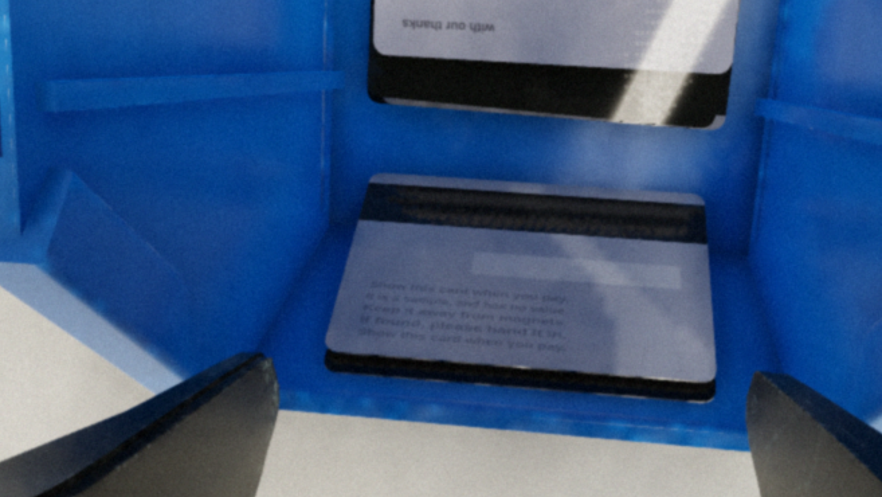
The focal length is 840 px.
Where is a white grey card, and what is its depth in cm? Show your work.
Location: (552, 300)
Edge pixels: (347, 259), (709, 289)
Span in the image = √((709 - 347)² + (289 - 259)²) = 363 px
Real span ≈ 8.5 cm
Distance from the camera = focal length · real span / span in the image = 840 · 8.5 / 363 = 19.7 cm
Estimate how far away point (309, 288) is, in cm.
20.6
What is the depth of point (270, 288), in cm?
19.3
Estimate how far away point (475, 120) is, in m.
0.215
